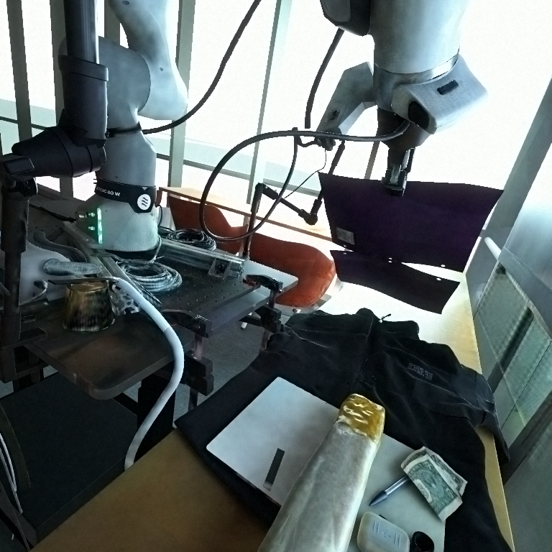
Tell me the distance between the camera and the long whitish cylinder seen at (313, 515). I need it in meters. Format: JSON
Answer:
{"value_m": 0.307}
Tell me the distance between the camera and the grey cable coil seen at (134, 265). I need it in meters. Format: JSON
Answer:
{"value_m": 0.682}
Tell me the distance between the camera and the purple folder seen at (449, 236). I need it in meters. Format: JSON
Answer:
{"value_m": 0.574}
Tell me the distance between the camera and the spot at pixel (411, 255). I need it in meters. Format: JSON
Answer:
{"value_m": 0.660}
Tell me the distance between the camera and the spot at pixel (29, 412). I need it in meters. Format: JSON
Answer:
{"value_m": 1.001}
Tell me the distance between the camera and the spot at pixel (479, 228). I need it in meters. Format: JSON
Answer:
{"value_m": 0.533}
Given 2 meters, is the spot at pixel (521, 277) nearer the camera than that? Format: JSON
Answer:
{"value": true}
